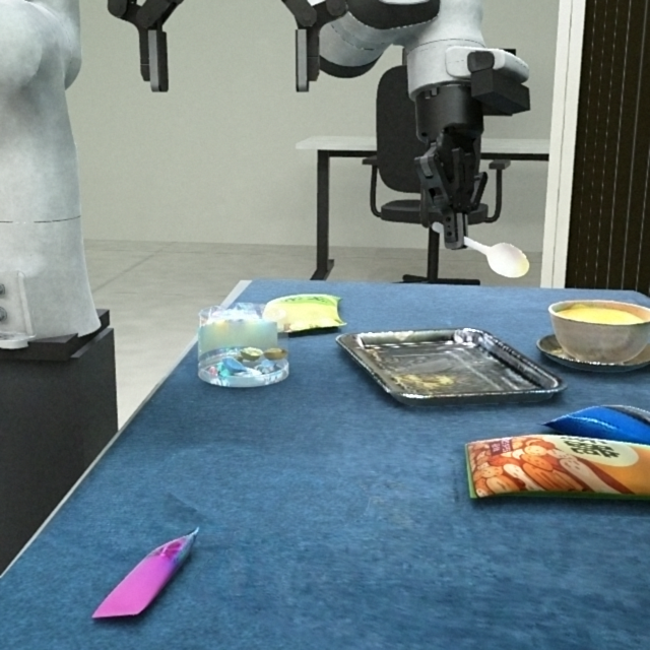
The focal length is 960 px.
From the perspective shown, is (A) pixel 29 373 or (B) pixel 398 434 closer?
(B) pixel 398 434

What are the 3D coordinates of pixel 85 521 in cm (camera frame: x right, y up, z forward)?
(-17.6, -14.4, 70.3)

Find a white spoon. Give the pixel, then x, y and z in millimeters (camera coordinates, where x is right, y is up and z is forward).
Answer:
[516,264], at (205, 65, 1023)

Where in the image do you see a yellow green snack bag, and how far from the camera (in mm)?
[316, 306], 1259 mm

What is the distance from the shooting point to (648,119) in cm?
164.4

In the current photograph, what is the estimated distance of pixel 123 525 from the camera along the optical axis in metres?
0.697

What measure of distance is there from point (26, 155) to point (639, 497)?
752 millimetres

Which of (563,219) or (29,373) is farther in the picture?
(563,219)

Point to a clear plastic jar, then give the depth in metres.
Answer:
(259, 351), 1.009 metres

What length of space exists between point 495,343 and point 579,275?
787mm

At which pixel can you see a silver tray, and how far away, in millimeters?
[445,369], 1085 millimeters

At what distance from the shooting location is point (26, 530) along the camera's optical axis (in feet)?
3.898

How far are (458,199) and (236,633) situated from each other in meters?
0.615

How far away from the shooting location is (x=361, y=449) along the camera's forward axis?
2.778ft

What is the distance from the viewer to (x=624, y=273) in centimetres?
172.6

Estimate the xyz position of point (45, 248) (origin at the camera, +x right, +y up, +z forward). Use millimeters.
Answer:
(-327, 90, 1120)

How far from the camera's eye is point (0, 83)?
1.009 meters

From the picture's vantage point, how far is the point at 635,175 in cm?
167.8

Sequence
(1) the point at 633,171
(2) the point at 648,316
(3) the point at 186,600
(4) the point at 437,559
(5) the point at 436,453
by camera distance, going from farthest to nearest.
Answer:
1. (1) the point at 633,171
2. (2) the point at 648,316
3. (5) the point at 436,453
4. (4) the point at 437,559
5. (3) the point at 186,600

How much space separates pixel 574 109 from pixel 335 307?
79.6 centimetres

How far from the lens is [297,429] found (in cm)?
89.5
